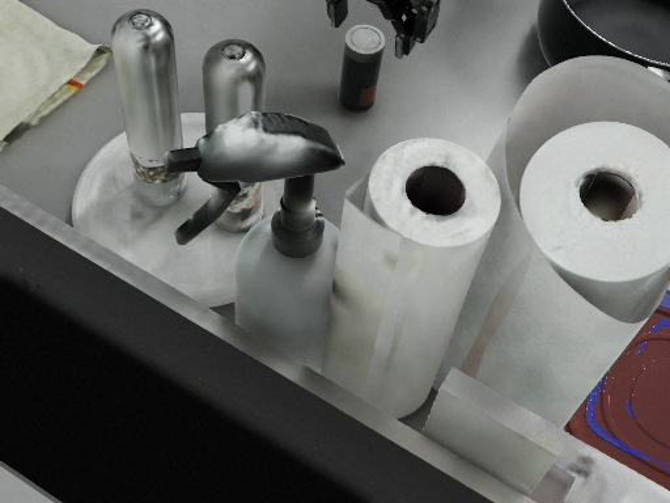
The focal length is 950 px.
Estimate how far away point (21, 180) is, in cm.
93.4
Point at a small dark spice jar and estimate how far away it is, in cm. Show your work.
Position in the image: (364, 81)
Edges: (340, 81), (377, 86)
Size in the image = √((377 - 340)² + (86 - 81)²) = 37 px
Physical size ≈ 3.9 cm
Depth = focal length × physical size / size in the image = 950 × 3.9 / 37 = 100.1 cm
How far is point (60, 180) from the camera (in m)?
0.937
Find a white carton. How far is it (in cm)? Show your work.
Position in the image: (493, 439)
Edges: (434, 399), (550, 466)
Size in the image = √((550 - 434)² + (466 - 399)²) = 134 px
Physical size ≈ 9.0 cm
Depth = focal length × physical size / size in the image = 950 × 9.0 / 134 = 63.8 cm
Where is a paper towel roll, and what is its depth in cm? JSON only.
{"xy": [452, 216], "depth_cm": 60.6}
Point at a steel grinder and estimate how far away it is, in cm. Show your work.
Position in the image: (160, 182)
Edges: (132, 173), (184, 193)
Size in the image = √((184 - 132)² + (193 - 173)²) = 56 px
Physical size ≈ 5.5 cm
Depth = focal length × physical size / size in the image = 950 × 5.5 / 56 = 93.3 cm
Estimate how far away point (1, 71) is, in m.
0.999
